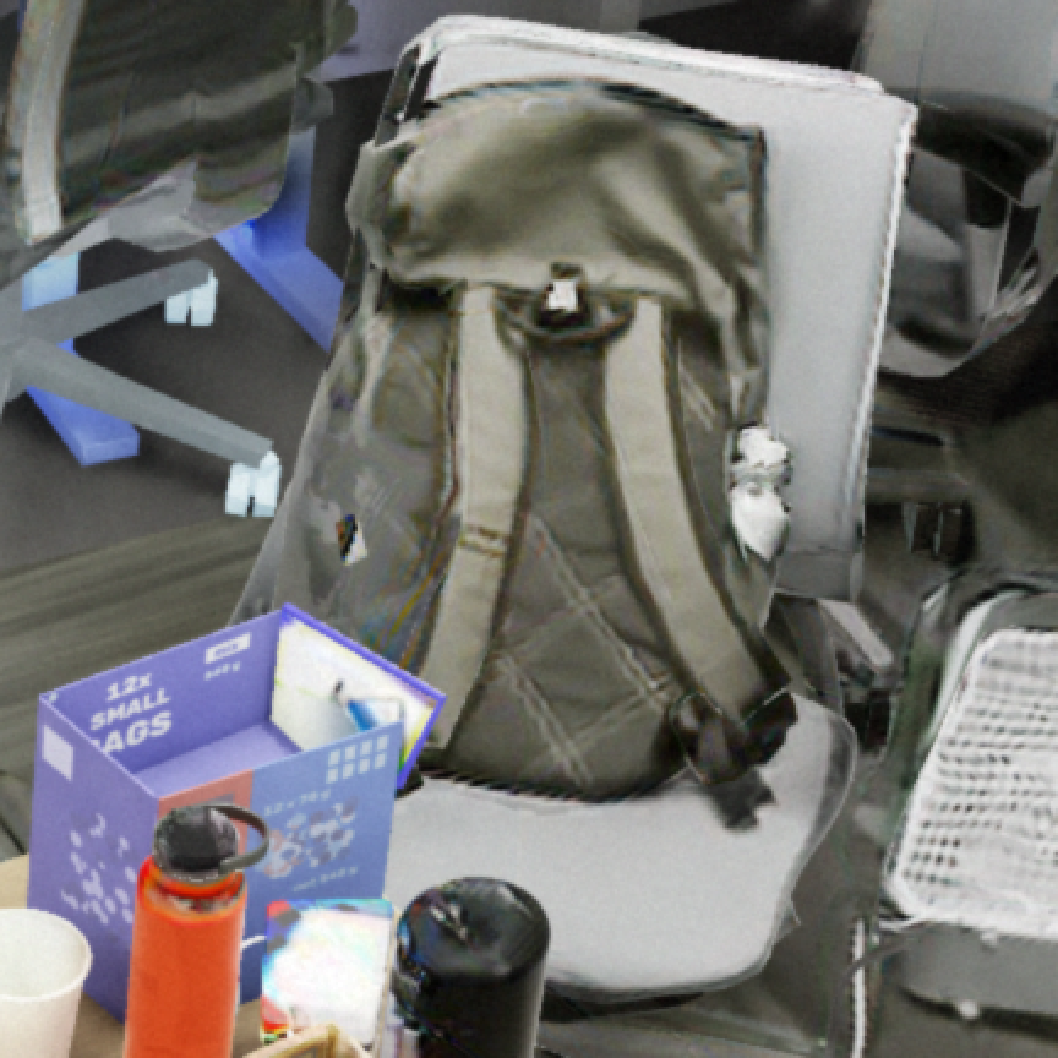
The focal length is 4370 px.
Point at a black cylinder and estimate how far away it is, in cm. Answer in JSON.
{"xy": [442, 997], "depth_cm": 293.8}
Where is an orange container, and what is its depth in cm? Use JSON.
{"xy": [182, 1005], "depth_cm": 293.8}
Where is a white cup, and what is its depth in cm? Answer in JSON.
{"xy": [40, 997], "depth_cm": 295.5}
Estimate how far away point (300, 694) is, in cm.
315.1
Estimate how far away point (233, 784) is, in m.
2.987
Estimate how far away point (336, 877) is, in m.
3.098
